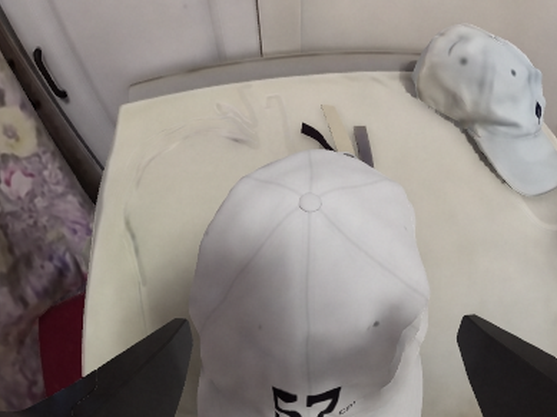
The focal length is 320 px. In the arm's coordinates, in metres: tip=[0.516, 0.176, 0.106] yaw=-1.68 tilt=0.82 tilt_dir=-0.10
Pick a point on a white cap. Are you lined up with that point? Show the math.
White cap: at (291, 357)
Where the gripper would land if lowered straight down: (319, 353)
Offset right in the picture ≈ -0.014 m
Offset up in the picture ≈ -0.003 m
Picture right, in the arm's axes = (cos(yaw), sin(yaw)) = (cos(-1.68), sin(-1.68)) = (-0.109, -0.994)
Picture up, in the arm's axes = (-sin(yaw), cos(yaw)) = (0.994, -0.109)
Move = offset right × picture right + offset up × picture up = -0.014 × (-0.109, -0.994) + (-0.003) × (0.994, -0.109) = (-0.001, 0.014) m
Goal = tip + move = (0.516, 0.176) + (-0.001, 0.014) = (0.515, 0.190) m
Distance to move = √((-0.001)² + 0.014²) = 0.014 m
Lined up (within 0.02 m)? 0.014 < 0.02, so yes
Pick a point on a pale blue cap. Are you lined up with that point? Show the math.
Pale blue cap: at (493, 102)
Where the gripper would land if lowered straight down: (319, 353)
Offset right in the picture ≈ 0.225 m
Offset up in the picture ≈ 0.273 m
Picture right, in the arm's axes = (cos(yaw), sin(yaw)) = (cos(-1.68), sin(-1.68)) = (-0.109, -0.994)
Picture up, in the arm's axes = (-sin(yaw), cos(yaw)) = (0.994, -0.109)
Move = offset right × picture right + offset up × picture up = 0.225 × (-0.109, -0.994) + 0.273 × (0.994, -0.109) = (0.247, -0.253) m
Goal = tip + move = (0.516, 0.176) + (0.247, -0.253) = (0.763, -0.077) m
Distance to move = √(0.247² + (-0.253)²) = 0.354 m
Lined up (within 0.02 m)? 0.354 ≥ 0.02, so no
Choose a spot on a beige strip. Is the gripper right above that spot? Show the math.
Beige strip: at (331, 112)
Where the gripper would land if lowered straight down: (319, 353)
Offset right in the picture ≈ 0.031 m
Offset up in the picture ≈ 0.306 m
Picture right, in the arm's axes = (cos(yaw), sin(yaw)) = (cos(-1.68), sin(-1.68)) = (-0.109, -0.994)
Picture up, in the arm's axes = (-sin(yaw), cos(yaw)) = (0.994, -0.109)
Move = offset right × picture right + offset up × picture up = 0.031 × (-0.109, -0.994) + 0.306 × (0.994, -0.109) = (0.301, -0.064) m
Goal = tip + move = (0.516, 0.176) + (0.301, -0.064) = (0.817, 0.112) m
Distance to move = √(0.301² + (-0.064)²) = 0.308 m
Lined up (within 0.02 m)? 0.308 ≥ 0.02, so no
